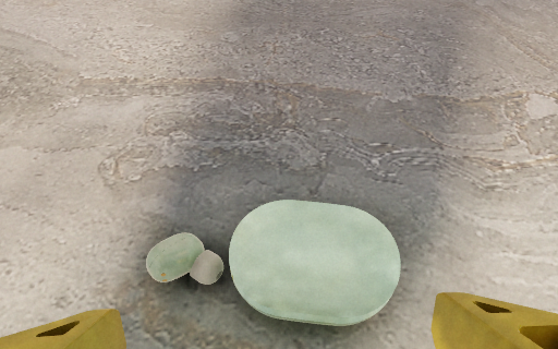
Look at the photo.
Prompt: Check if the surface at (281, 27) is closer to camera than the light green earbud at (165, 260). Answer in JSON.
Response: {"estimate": false}

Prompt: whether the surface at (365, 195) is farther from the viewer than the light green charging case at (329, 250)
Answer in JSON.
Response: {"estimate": true}

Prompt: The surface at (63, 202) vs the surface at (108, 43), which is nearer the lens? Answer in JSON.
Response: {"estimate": "surface at (63, 202)"}

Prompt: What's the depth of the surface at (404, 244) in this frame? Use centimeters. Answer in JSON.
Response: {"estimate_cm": 15.6}

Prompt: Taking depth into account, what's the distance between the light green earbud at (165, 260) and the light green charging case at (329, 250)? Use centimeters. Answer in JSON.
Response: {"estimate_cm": 5.9}

